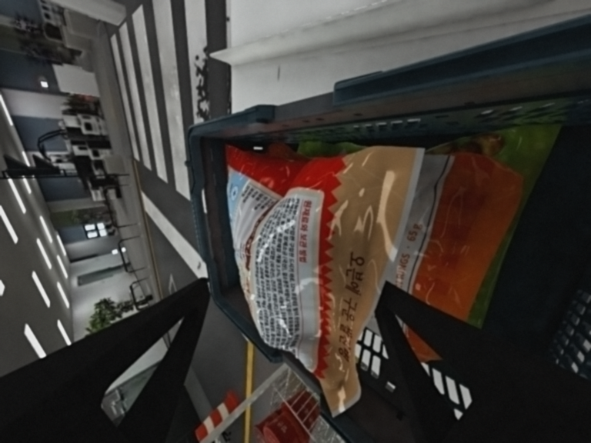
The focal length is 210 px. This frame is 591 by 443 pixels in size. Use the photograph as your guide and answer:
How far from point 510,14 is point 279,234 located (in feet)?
0.755

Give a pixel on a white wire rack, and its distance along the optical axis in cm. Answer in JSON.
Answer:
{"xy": [296, 425], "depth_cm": 59.6}

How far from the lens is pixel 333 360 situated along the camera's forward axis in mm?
134

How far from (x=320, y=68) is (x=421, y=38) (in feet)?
0.381

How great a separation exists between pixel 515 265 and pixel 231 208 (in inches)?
9.73

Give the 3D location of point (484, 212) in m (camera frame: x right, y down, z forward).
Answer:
(0.103, -0.005, 0.111)

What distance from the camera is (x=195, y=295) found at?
96 mm

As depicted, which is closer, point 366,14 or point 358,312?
point 358,312

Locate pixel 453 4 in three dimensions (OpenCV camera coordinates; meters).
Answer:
(0.119, -0.163, 0.154)

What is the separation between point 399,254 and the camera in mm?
145

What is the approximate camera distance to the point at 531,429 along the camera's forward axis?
41 millimetres

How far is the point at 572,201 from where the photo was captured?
0.478 ft

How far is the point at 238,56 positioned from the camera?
33.7 centimetres

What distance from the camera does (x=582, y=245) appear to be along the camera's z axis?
0.147 meters

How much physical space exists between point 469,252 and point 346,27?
23.3 cm

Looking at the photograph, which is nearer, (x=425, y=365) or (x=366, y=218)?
(x=366, y=218)

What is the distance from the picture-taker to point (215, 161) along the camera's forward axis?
0.738 feet

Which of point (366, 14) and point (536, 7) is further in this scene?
point (366, 14)
